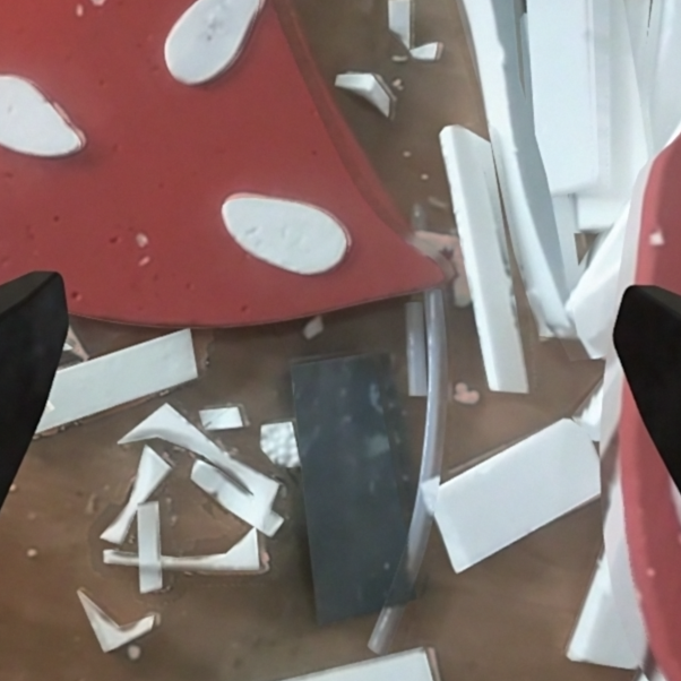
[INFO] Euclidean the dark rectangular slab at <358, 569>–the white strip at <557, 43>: 273 mm.
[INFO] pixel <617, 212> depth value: 345 mm.
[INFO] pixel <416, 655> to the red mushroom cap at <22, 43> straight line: 339 mm.
